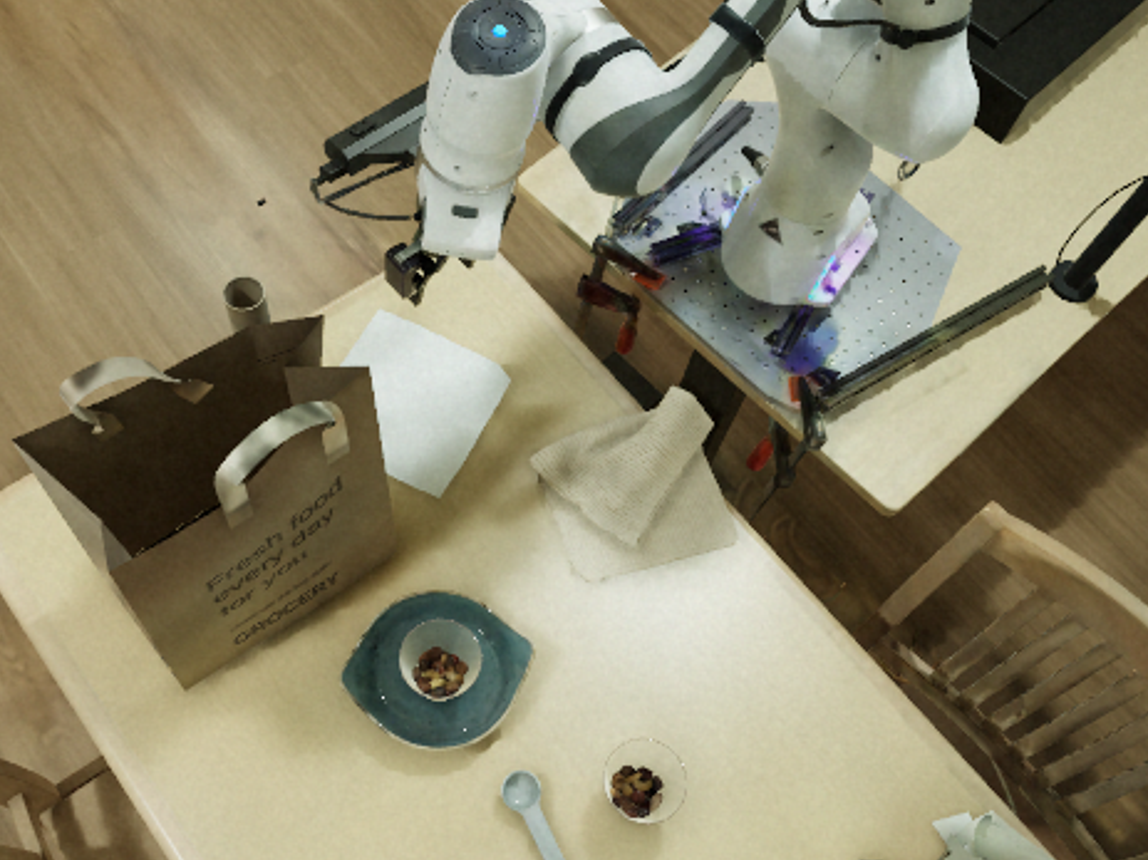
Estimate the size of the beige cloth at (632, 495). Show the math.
Physical span ≈ 21.2 cm
Opposite edges: (558, 527), (709, 463)
Apparent span = √((709 - 558)² + (527 - 463)²) = 164 px
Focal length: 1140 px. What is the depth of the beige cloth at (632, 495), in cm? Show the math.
Distance from the camera = focal length × physical span / apparent span = 1140 × 21.2 / 164 = 147.4 cm
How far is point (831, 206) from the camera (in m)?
1.324
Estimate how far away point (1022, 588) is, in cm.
224.5
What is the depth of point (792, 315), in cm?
148.6
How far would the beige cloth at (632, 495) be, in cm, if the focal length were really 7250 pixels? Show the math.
Distance from the camera = focal length × physical span / apparent span = 7250 × 21.2 / 164 = 937.2 cm
